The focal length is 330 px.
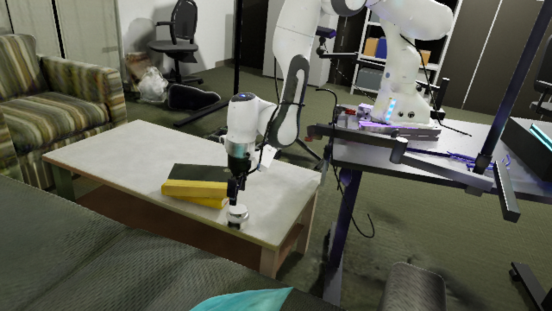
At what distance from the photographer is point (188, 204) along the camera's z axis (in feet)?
3.929

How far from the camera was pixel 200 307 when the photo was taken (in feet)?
2.114

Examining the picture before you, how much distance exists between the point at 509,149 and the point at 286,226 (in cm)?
84.6

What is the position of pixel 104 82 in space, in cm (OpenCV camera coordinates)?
(-106.0, -45.1, 203.0)

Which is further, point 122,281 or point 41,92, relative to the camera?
point 41,92

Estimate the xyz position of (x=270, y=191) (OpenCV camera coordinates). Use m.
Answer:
(-0.023, 0.145, 1.332)

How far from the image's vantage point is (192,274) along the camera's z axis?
36.72 inches

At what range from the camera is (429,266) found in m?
1.675

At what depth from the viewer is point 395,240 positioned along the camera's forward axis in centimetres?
183.3

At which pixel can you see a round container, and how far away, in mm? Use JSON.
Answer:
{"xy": [241, 221], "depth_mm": 1078}

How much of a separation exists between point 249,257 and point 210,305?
724 mm

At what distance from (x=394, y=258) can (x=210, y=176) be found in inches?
42.80

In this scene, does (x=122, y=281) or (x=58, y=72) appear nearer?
(x=122, y=281)

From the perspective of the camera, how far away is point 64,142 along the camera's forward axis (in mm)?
1861

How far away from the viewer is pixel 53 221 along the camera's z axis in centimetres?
114.2

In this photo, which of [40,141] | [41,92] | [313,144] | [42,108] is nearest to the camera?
[40,141]

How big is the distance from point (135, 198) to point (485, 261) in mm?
1854

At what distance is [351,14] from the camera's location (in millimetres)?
847
